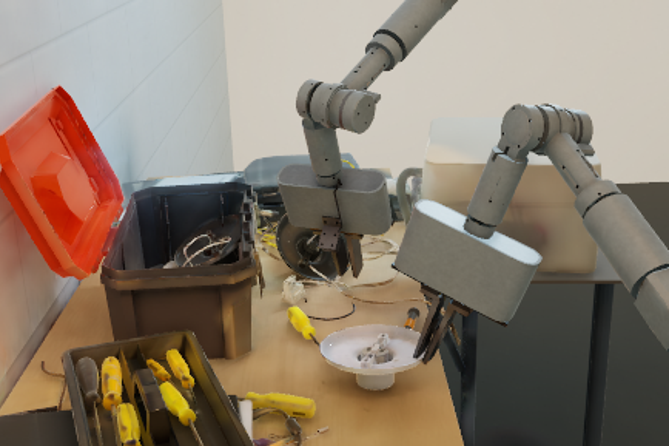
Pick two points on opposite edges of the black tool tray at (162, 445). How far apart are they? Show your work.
Physical size ≈ 17.2 cm
Edges: (78, 440), (233, 408)
Size in pixels = √((233 − 78)² + (440 − 408)²) = 158 px
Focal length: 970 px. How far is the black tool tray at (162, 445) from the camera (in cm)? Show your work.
Depth = focal length × physical size / size in pixels = 970 × 17.2 / 158 = 105.6 cm
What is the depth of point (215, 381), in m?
1.15
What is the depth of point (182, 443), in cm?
107.9
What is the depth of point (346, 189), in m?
1.34
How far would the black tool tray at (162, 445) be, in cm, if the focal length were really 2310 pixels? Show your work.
Depth = focal length × physical size / size in pixels = 2310 × 17.2 / 158 = 251.5 cm
